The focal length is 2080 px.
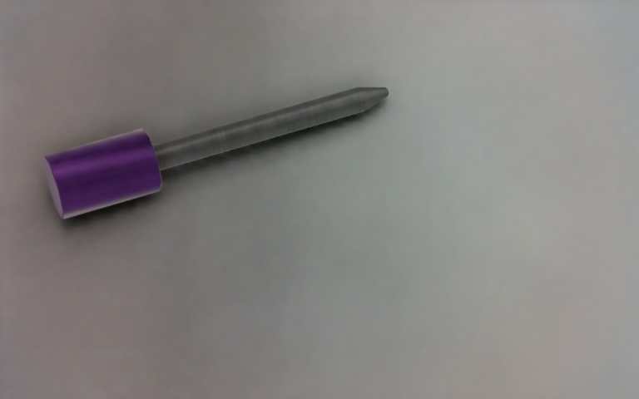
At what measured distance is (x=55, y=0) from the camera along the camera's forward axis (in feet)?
1.65

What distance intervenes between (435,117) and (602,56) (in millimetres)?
45

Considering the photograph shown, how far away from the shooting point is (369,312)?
481 millimetres

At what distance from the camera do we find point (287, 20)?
19.83 inches

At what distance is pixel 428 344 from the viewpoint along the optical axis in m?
0.48

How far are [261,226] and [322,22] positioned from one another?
0.178 feet

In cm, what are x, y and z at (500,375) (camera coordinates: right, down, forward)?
(4.2, 4.0, 47.8)

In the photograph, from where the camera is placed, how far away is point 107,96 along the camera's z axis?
49.4 cm

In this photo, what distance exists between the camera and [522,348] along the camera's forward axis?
0.48 metres

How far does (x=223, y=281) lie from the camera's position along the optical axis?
1.578 feet

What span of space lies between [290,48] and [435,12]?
3.7cm

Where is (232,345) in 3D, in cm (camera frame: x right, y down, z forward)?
(-2.0, 3.3, 47.6)

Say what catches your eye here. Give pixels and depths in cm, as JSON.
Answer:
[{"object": "pin", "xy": [100, 182], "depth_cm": 47.1}]

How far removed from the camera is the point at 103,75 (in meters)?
0.50

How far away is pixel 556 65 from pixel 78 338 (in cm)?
13.3
